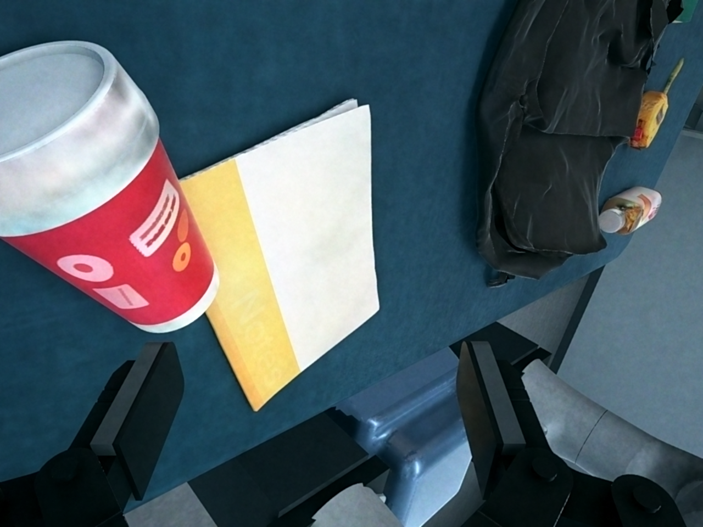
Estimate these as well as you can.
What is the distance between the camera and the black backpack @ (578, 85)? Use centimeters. approx. 50.0 cm
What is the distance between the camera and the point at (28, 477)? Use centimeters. approx. 10.4 cm
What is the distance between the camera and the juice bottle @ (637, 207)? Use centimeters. approx. 80.1 cm
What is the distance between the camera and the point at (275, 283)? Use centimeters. approx. 33.8 cm
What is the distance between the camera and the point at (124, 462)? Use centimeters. approx. 11.0 cm
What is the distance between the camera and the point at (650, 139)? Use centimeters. approx. 74.9 cm
